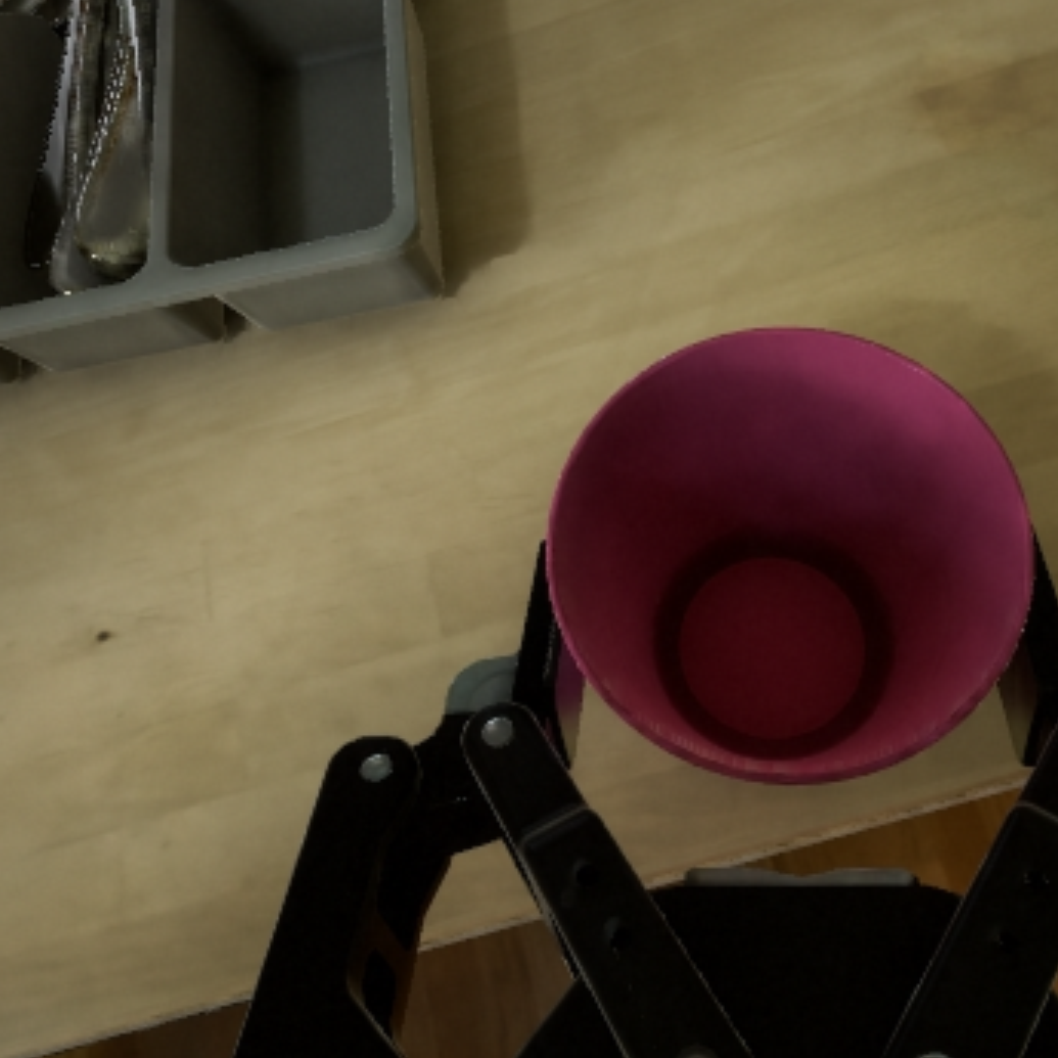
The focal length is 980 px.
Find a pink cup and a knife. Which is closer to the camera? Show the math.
Pink cup: at (771, 636), depth ~ 23.4 cm
Knife: at (53, 170), depth ~ 29.5 cm
Comparison: 23.4 < 29.5
Closer: pink cup
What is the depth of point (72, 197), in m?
0.282
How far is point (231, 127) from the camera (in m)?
0.295
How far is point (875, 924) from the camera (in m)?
0.124
